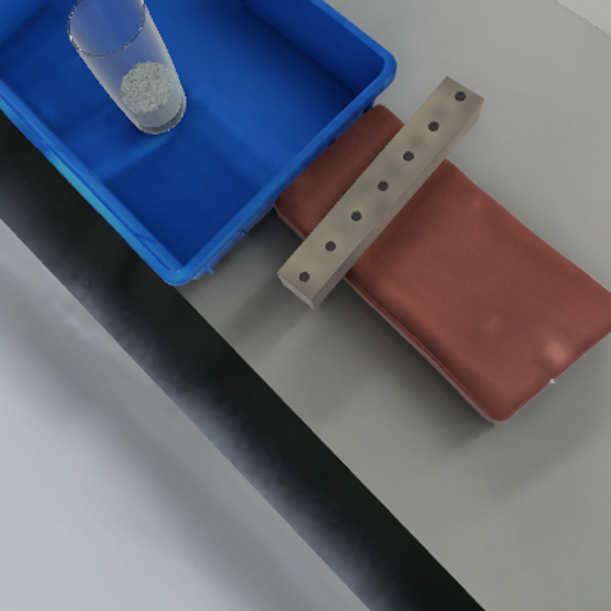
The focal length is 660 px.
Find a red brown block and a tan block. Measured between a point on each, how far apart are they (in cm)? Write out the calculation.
Red brown block: pixel (439, 300), depth: about 47.1 cm
Tan block: pixel (394, 185), depth: about 46.3 cm
Offset across the image: about 8.8 cm
Depth offset = 47.1 - 46.3 = 0.8 cm
Distance = sqrt(offset across the image^2 + depth offset^2) = sqrt(8.8^2 + 0.8^2) = 8.8 cm
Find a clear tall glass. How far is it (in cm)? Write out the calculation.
Position in the image: (129, 72)
Edge pixels: (98, 78), (164, 44)
Size in pixels = sqrt((164 - 98)^2 + (78 - 44)^2) = 74 px
Real size: about 5.9 cm
Depth = focal length * real size / size in pixels = 660 * 5.9 / 74 = 52.6 cm
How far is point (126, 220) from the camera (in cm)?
54.2
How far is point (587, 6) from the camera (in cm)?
53.9
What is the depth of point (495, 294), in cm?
46.1
